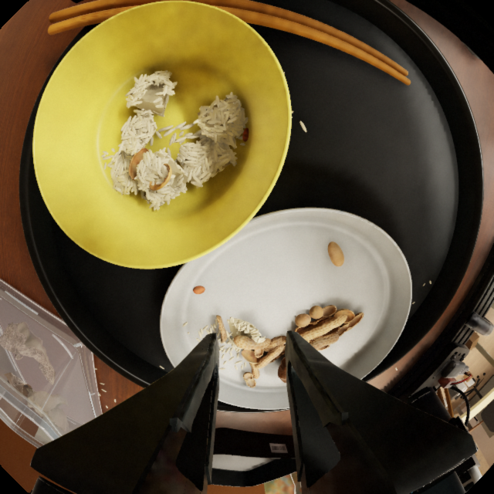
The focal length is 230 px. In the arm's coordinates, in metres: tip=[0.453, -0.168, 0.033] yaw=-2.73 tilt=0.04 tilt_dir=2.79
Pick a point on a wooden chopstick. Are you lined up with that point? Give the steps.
Wooden chopstick: at (333, 42)
Going straight down, the gripper lands at: (247, 281)
Error right in the picture ≈ 0.051 m
Error up in the picture ≈ 0.149 m
Picture right, in the arm's axes = (cos(yaw), sin(yaw)) = (cos(-2.73), sin(-2.73)) = (-0.916, -0.400)
Picture up, in the arm's axes = (-sin(yaw), cos(yaw)) = (0.400, -0.916)
Move = error right × picture right + error up × picture up = 0.051 × (-0.916, -0.400) + 0.149 × (0.400, -0.916) = (0.013, -0.157) m
New position = tip + move = (0.453, -0.168) + (0.013, -0.157) = (0.466, -0.325) m
Distance to move = √(0.013² + (-0.157)²) = 0.158 m
Lined up (within 0.02 m)? 0.158 ≥ 0.02, so no
